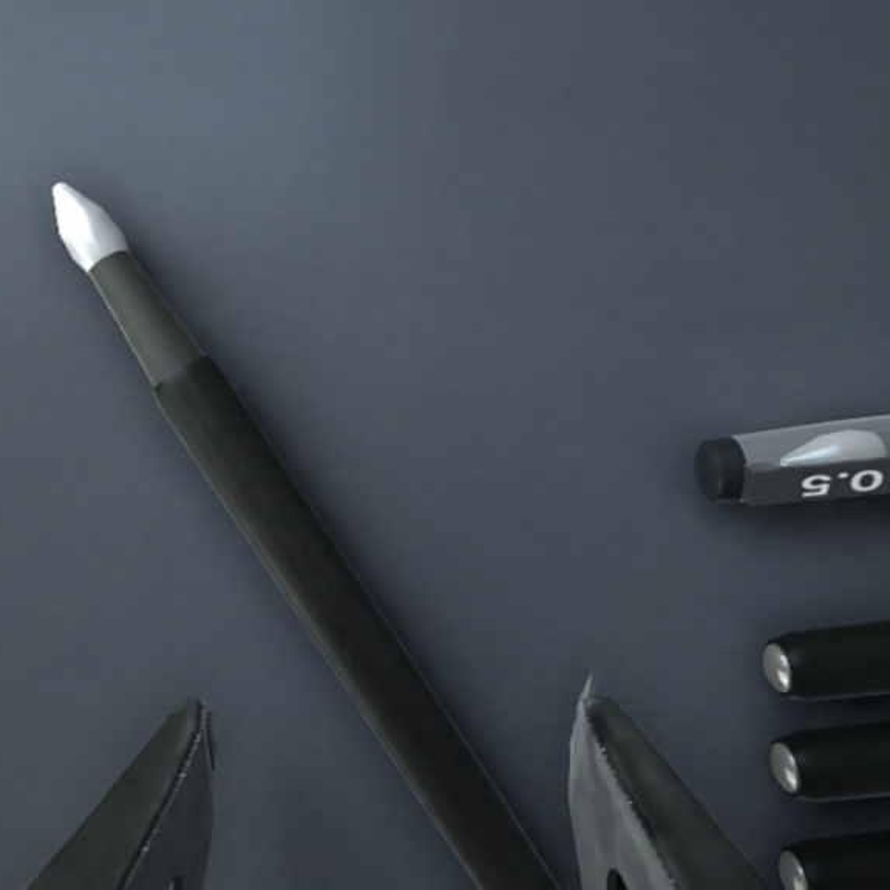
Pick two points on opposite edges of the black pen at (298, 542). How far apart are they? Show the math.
Actual size ~ 1.0 cm
Edges: (264, 565), (324, 526)
Size in pixels = sqrt((324 - 264)**2 + (565 - 526)**2) = 72 px
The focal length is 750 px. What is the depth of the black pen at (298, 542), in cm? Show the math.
Distance from the camera = focal length * actual size / size in pixels = 750 * 1.0 / 72 = 10.4 cm
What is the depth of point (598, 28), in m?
0.113
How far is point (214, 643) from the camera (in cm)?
11.9
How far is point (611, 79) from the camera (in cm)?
11.4
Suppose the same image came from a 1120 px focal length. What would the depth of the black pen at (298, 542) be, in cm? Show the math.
Distance from the camera = focal length * actual size / size in pixels = 1120 * 1.0 / 72 = 15.6 cm
